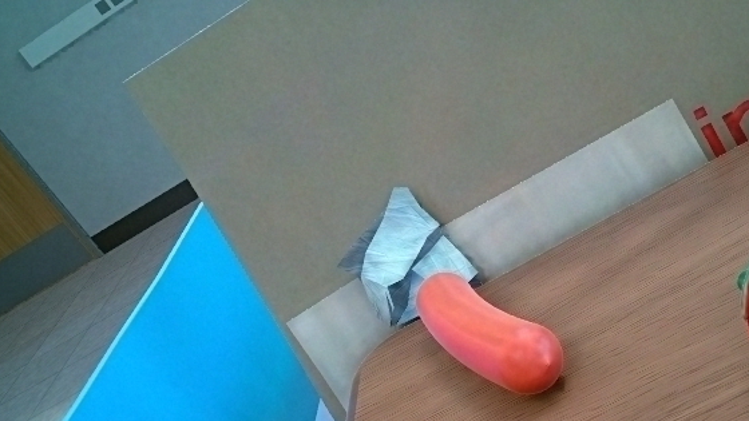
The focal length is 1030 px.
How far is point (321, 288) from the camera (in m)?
0.502
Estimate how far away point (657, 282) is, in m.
0.400
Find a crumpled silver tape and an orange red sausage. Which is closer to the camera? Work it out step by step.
Crumpled silver tape: at (385, 261), depth ≈ 48.9 cm
Orange red sausage: at (451, 308), depth ≈ 41.8 cm
Compare the depths: 41.8 < 48.9
Closer: orange red sausage
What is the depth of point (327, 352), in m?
0.512
